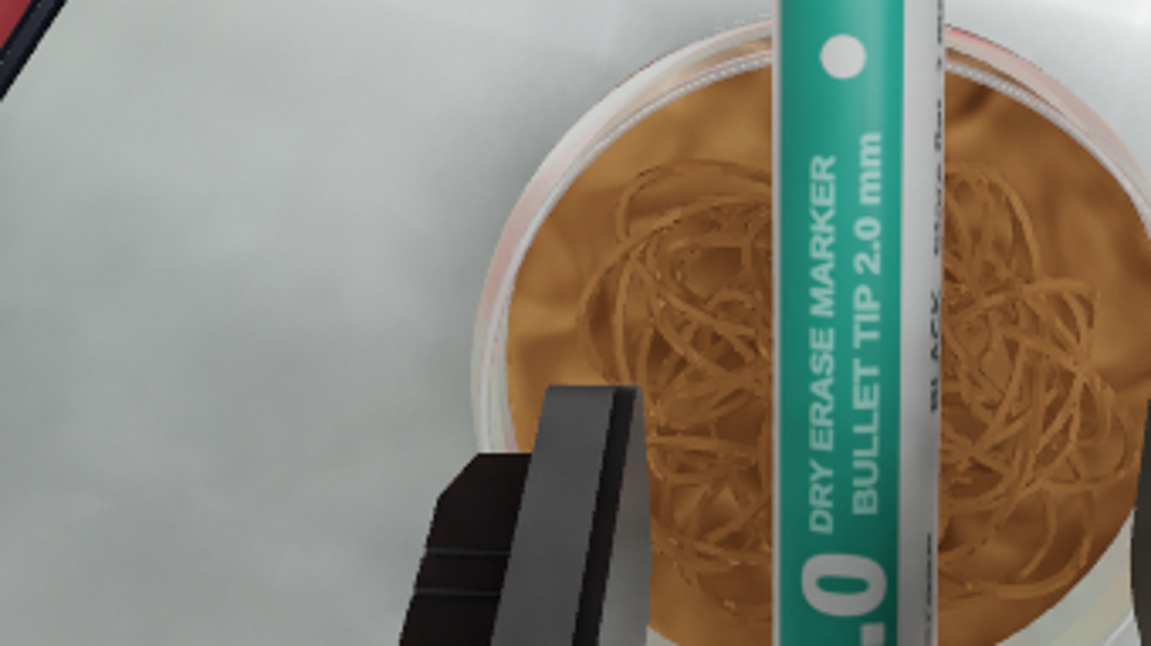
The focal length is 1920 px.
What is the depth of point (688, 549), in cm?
21.9
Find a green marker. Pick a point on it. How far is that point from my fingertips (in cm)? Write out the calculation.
Where the fingertips would meet: pixel (895, 522), depth: about 14.4 cm
Green marker: pixel (858, 475), depth: about 18.1 cm
Forward = object depth - fingertip depth = 18.1 - 14.4 = 3.7 cm
Right of the fingertips: about -0.2 cm
Down from the fingertips: about 0.0 cm
Total distance = sqrt(forward^2 + right^2 + down^2) = sqrt(3.7^2 + (-0.2)^2 + 0.0^2) = 3.7 cm
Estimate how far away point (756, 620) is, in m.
0.22
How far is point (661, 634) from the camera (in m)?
0.23
